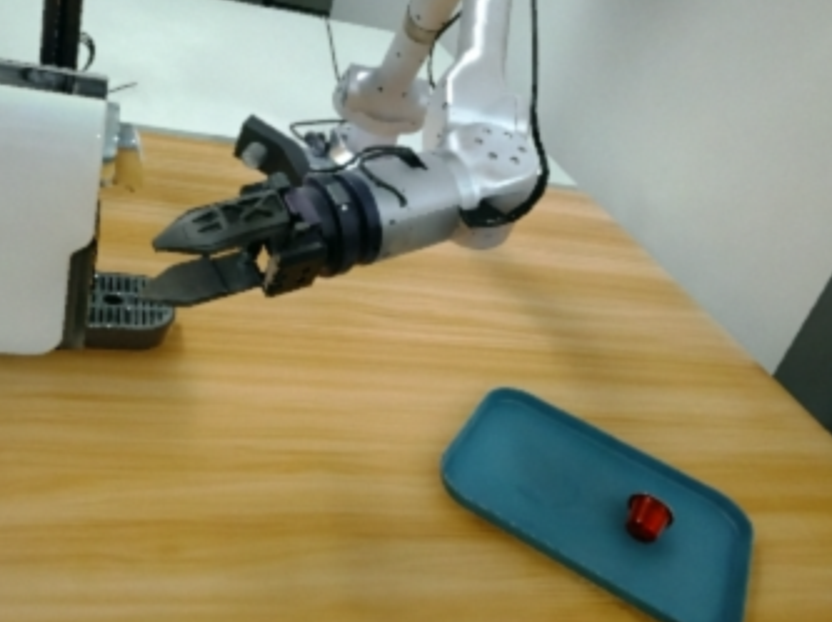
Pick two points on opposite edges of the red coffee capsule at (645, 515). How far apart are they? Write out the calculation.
Physical size ~ 3.8 cm
Opposite edges: (627, 534), (661, 499)
Size in the image = sqrt((661 - 627)**2 + (534 - 499)**2) = 49 px
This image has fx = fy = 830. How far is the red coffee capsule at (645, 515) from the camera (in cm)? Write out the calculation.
Depth = focal length * physical size / size in the image = 830 * 3.8 / 49 = 64.4 cm
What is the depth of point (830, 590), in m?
0.653
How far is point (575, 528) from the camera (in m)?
0.639
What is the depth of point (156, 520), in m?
0.552
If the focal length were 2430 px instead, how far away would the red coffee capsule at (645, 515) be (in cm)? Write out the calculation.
Depth = focal length * physical size / size in the image = 2430 * 3.8 / 49 = 188.4 cm
